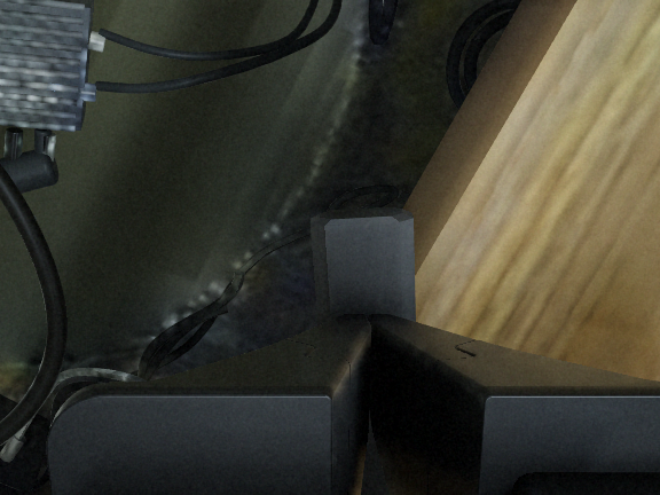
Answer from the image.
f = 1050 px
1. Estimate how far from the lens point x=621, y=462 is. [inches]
Roughly 4.2 inches
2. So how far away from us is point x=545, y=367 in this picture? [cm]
Roughly 11.9 centimeters
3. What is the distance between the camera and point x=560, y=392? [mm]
Roughly 105 millimeters
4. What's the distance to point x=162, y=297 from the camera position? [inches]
Roughly 45.4 inches
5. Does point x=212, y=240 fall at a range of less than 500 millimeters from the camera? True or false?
False
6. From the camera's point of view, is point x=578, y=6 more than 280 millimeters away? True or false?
False
